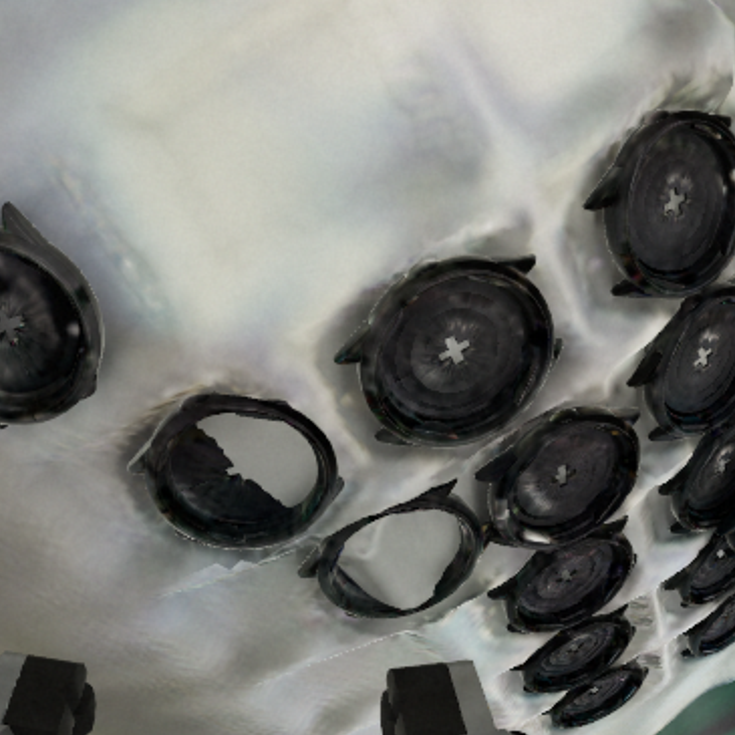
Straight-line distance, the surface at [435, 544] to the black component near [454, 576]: 1.3 centimetres.
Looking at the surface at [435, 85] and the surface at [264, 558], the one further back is the surface at [264, 558].
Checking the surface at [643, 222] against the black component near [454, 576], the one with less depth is the surface at [643, 222].
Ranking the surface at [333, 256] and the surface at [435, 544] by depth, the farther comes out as the surface at [435, 544].
